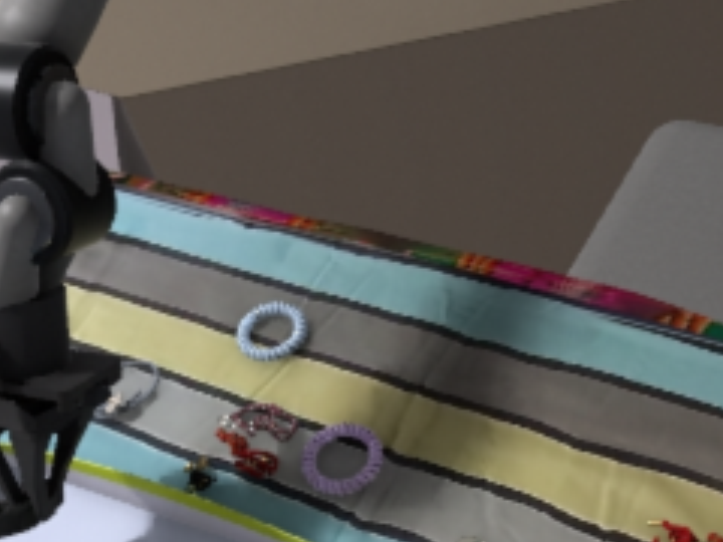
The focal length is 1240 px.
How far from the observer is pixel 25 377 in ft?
2.260

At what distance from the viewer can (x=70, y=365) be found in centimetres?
71.1

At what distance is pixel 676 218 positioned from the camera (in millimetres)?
1321

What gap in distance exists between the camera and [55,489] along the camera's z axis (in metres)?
0.736

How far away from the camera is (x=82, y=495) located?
0.831 m

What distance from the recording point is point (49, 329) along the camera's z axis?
691 millimetres

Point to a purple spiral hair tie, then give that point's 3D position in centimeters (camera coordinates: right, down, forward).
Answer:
[356,483], at (-0.4, 13.6, 78.8)

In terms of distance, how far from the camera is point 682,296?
1.251m
